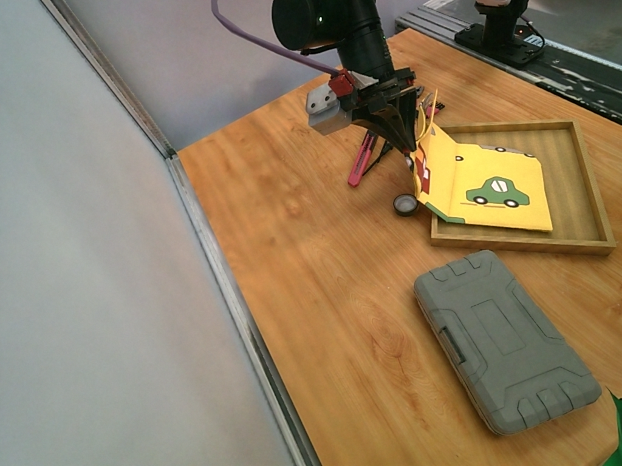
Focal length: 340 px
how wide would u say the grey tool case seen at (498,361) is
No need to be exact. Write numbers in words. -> Twelve centimetres
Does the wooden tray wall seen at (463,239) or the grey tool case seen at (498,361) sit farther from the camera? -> The wooden tray wall
